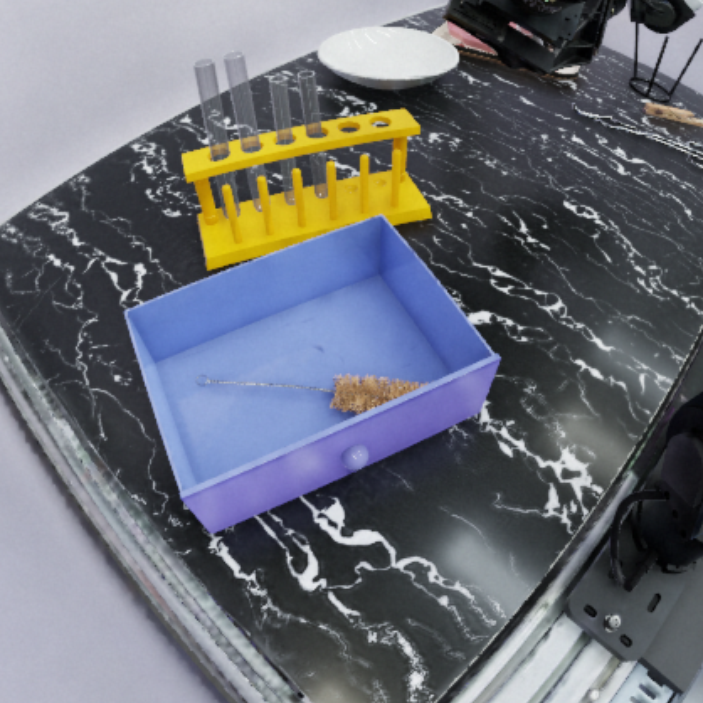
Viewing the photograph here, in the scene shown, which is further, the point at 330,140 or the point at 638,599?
the point at 330,140

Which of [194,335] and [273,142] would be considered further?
[273,142]

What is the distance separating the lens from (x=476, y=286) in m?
0.49

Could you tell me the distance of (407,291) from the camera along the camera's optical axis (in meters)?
0.45

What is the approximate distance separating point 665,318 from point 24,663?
0.56 meters

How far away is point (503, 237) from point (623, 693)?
427 mm

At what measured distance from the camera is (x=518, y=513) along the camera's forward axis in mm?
368

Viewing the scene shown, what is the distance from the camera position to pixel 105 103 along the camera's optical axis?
2.123ft

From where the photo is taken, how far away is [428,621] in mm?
325

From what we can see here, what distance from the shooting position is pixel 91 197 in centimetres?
59.6

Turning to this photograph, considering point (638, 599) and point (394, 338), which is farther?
point (394, 338)

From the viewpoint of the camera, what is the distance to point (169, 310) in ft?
1.34

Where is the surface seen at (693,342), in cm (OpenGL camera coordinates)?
(33.6, 1.5, -45.8)

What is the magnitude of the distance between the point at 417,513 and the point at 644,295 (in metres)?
0.33

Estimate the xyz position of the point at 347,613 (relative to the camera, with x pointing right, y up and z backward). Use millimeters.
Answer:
(-1, -173, -329)

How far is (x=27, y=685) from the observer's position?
13.6cm

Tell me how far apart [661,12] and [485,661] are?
0.68 m

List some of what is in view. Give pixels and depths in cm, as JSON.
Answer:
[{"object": "brown test tube brush", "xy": [369, 391], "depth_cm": 40.7}, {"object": "yellow test tube rack", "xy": [261, 239], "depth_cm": 51.4}, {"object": "white round plate", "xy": [380, 51], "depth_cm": 78.2}, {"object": "blue box", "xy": [283, 338], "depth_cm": 45.8}, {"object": "clear glass tube", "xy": [211, 110], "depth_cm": 42.7}]
